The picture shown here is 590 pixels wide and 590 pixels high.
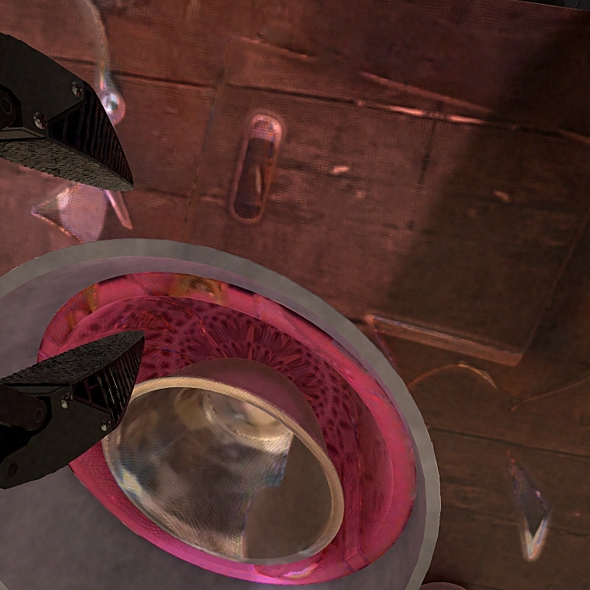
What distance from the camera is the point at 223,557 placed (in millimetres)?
312

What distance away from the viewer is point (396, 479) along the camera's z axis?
0.235 m

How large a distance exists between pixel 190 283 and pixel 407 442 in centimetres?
15.1

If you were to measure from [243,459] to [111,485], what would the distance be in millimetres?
111

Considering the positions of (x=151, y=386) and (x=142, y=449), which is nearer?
(x=151, y=386)

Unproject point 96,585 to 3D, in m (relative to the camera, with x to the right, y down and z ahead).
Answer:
(-0.152, 0.223, 0.298)

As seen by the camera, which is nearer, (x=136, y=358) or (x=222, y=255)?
(x=136, y=358)

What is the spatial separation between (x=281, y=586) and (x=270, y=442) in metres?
0.110

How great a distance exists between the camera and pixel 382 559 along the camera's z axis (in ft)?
0.884

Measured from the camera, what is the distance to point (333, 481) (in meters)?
0.246

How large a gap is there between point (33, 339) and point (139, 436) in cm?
10.9

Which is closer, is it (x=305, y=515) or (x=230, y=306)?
(x=230, y=306)

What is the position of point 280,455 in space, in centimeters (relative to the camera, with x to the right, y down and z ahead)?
(-1.4, 14.5, 35.1)

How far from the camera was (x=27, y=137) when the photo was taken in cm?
11.3

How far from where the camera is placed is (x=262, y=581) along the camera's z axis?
316 mm

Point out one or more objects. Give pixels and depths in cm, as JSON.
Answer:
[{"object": "steel bowl", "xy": [212, 427], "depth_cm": 36.1}]

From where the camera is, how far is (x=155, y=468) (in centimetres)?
32.5

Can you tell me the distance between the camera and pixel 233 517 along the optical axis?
33.0cm
